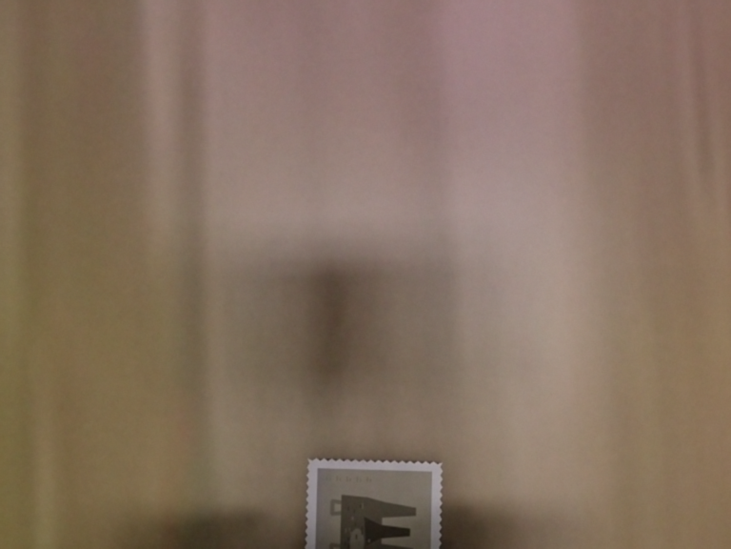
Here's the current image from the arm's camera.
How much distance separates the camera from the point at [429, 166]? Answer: 0.14m
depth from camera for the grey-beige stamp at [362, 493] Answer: 0.13m
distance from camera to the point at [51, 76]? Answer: 0.14m
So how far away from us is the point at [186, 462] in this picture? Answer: 0.13m
